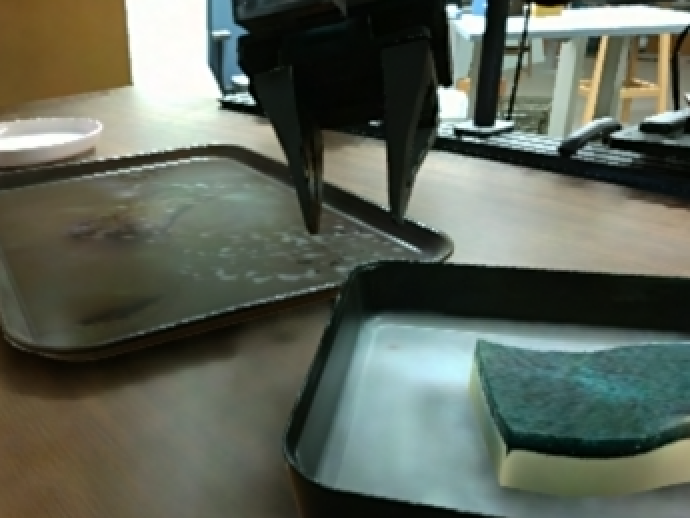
the white plate @ 59,139 distance from lens: 33.0 in
lens-to-point at 653,483 distance: 10.0 in
the point at 121,75 camera distance: 50.1 in
